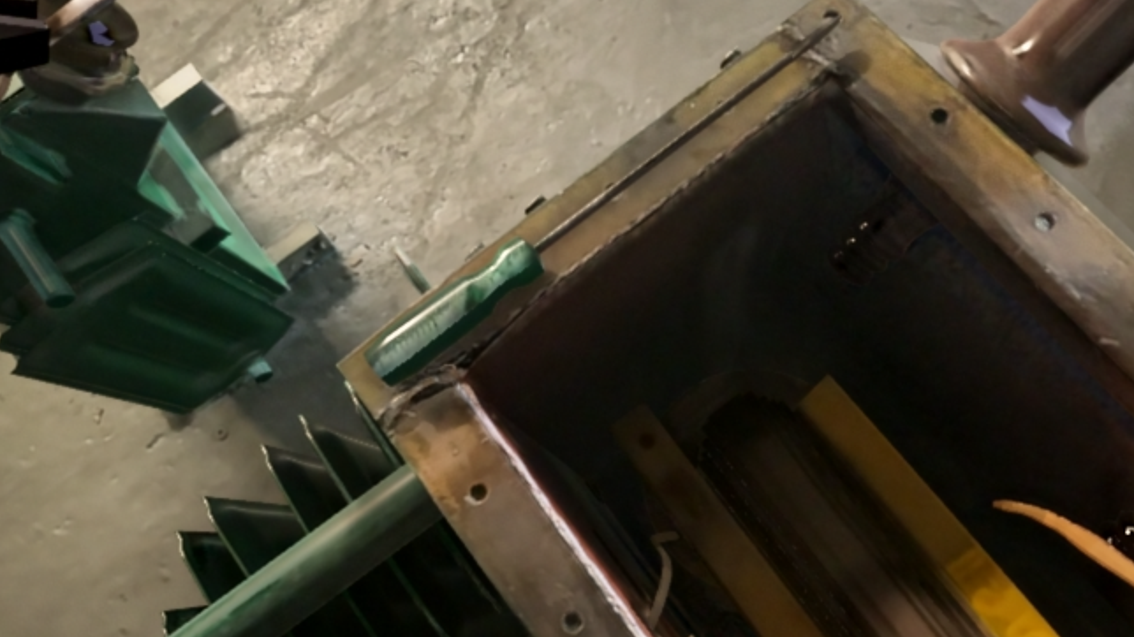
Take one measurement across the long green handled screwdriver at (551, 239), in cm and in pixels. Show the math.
Physical size ~ 37.4 cm
Endpoints: (375, 372), (834, 27)
Apparent size = sqrt((834 - 375)**2 + (372 - 27)**2) = 574 px
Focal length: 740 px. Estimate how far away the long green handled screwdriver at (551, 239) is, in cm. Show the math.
Depth = focal length * physical size / apparent size = 740 * 37.4 / 574 = 48.2 cm
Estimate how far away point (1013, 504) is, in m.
0.607
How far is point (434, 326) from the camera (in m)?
0.454
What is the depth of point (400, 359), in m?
0.452
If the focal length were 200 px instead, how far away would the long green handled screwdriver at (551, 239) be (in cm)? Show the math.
Depth = focal length * physical size / apparent size = 200 * 37.4 / 574 = 13.0 cm
